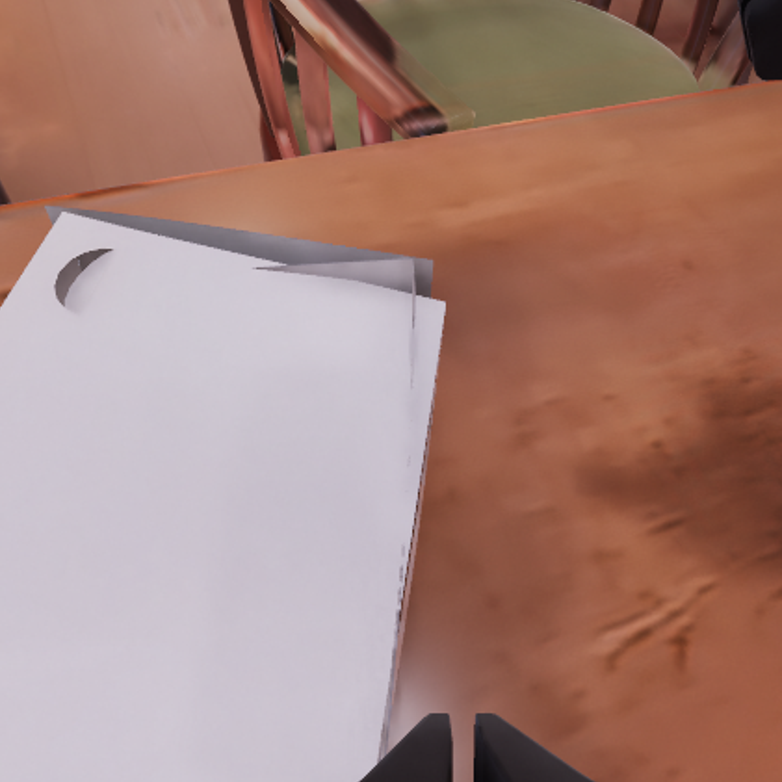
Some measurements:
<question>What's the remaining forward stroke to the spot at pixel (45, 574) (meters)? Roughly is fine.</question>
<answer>0.06 m.</answer>
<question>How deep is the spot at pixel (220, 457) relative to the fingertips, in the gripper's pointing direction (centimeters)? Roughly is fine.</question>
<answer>8 cm.</answer>
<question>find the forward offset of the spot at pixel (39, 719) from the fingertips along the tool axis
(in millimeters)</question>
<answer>39 mm.</answer>
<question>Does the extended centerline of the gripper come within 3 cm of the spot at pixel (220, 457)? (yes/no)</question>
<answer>No.</answer>
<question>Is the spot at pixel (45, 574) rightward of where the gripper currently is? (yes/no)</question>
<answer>No.</answer>
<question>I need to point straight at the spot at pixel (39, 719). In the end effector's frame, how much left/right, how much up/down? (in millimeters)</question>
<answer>Left 79 mm, down 18 mm.</answer>
